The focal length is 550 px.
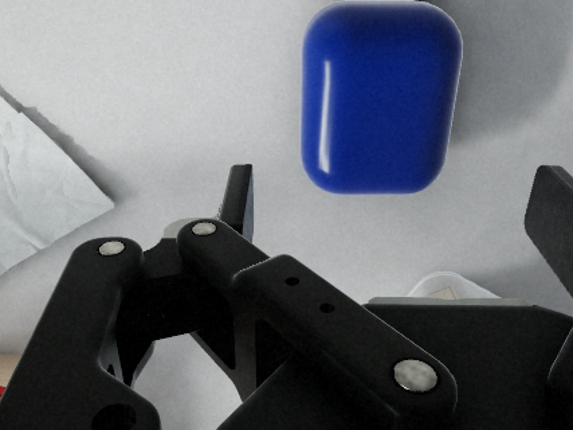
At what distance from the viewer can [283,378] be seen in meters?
0.084

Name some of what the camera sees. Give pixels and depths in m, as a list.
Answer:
- blue rounded block (411, 59): 0.223 m

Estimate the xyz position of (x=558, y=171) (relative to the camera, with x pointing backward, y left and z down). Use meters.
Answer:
(-0.150, -0.074, -0.012)

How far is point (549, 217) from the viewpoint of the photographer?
149mm

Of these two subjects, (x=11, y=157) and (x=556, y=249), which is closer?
(x=556, y=249)

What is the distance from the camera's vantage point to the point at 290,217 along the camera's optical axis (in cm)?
31.7

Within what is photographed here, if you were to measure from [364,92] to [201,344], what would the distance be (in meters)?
0.144

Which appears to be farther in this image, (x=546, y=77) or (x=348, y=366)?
(x=546, y=77)

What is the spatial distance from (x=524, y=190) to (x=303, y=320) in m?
0.262

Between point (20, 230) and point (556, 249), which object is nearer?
point (556, 249)

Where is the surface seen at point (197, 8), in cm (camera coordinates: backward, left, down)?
(-26.0, 4.2, -9.8)

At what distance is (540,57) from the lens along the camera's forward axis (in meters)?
0.273

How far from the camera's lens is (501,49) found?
0.889 ft

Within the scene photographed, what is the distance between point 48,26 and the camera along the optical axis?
0.264 meters

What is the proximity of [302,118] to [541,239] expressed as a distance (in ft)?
0.416

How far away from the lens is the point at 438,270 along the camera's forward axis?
337mm

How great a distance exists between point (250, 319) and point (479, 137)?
23.3 centimetres

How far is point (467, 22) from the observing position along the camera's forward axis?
26.5 centimetres
